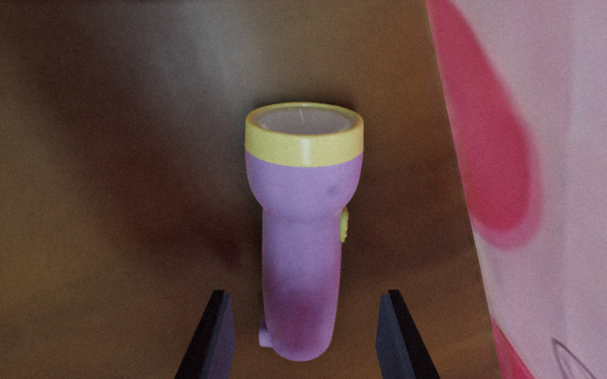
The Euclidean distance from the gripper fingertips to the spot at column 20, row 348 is 0.153 metres.
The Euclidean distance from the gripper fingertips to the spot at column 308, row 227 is 0.040 metres.
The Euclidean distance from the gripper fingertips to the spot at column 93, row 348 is 0.126 metres.
